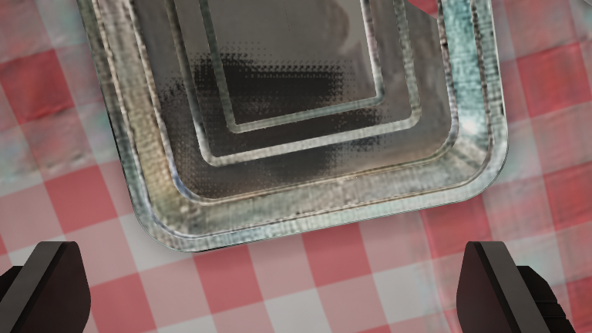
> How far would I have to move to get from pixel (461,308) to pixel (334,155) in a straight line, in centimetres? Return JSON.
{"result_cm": 16.1}
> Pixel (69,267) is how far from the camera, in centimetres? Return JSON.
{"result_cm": 12.0}
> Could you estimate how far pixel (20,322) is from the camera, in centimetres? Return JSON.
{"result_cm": 10.0}
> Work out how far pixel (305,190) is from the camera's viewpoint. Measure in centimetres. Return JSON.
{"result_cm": 28.4}
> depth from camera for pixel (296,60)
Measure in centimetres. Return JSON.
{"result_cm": 27.4}
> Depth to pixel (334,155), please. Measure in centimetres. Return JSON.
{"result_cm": 28.3}
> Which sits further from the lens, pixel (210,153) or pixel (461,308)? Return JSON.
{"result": "pixel (210,153)"}
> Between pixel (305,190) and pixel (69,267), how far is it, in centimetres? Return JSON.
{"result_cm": 17.3}
